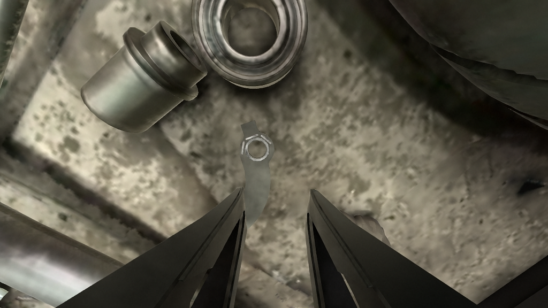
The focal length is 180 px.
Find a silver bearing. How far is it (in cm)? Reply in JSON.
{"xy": [208, 41], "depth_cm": 8.2}
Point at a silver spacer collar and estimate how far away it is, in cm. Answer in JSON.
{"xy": [158, 63], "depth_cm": 7.0}
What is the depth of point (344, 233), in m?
0.055
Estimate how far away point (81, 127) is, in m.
0.103
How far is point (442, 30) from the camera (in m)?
0.063
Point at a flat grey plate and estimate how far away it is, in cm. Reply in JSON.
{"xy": [259, 185], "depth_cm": 11.6}
